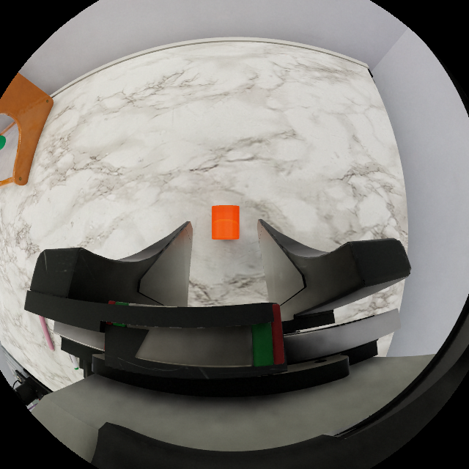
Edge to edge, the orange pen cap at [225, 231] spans 2.5 centimetres.
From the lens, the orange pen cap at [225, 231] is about 16.6 centimetres away.
